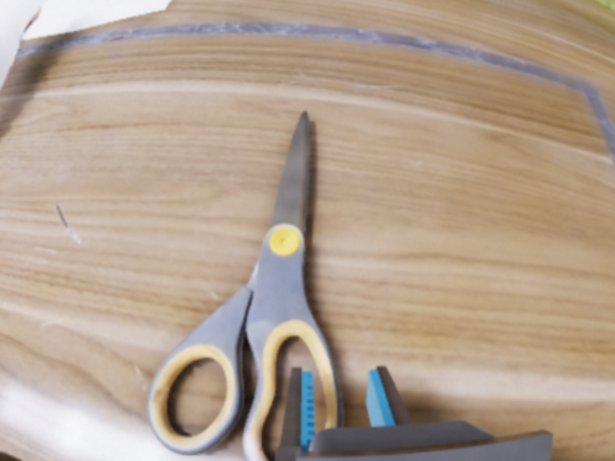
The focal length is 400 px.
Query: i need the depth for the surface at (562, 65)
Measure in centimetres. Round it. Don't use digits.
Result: thirty centimetres
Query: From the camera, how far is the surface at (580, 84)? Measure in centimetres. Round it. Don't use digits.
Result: twenty-nine centimetres
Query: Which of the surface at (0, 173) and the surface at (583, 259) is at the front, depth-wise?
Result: the surface at (583, 259)
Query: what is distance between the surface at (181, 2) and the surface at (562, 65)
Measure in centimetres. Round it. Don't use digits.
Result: thirty-seven centimetres
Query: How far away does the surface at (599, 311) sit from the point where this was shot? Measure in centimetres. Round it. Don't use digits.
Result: eighteen centimetres
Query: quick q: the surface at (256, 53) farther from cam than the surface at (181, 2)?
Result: nope
